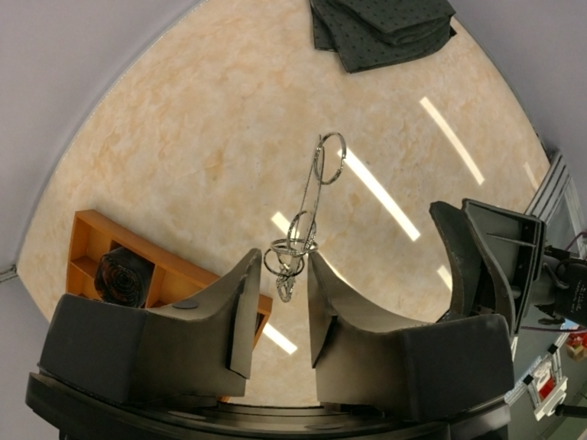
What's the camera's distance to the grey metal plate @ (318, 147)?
11.4 centimetres.

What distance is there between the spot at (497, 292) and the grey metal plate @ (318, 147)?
18.0 centimetres.

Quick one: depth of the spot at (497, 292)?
15.2 centimetres.

